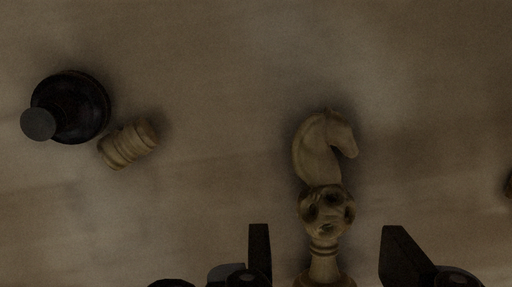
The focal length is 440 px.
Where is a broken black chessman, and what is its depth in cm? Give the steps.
Position in the image: (87, 108)
Endpoints: (62, 143), (70, 70)
Size in pixels = √((70 − 62)² + (143 − 70)²) = 73 px
Physical size ≈ 3.1 cm
Distance from the camera = focal length × physical size / size in pixels = 440 × 3.1 / 73 = 18.7 cm
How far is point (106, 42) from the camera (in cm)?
18.1
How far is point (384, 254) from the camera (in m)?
0.159
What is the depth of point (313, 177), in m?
0.181
